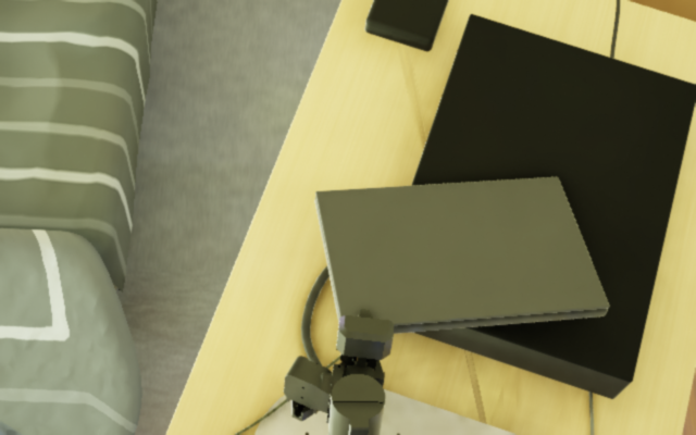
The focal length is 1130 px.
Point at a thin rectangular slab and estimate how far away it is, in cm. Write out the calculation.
Pixel: (393, 231)
Opposite edges: (327, 264), (587, 248)
Apparent size = sqrt((587 - 327)^2 + (264 - 248)^2) = 260 px
Actual size: about 34.2 cm
Distance = focal length * actual size / apparent size = 1130 * 34.2 / 260 = 148.6 cm
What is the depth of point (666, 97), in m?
1.656
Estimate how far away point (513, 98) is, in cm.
163.6
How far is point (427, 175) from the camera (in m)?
1.574
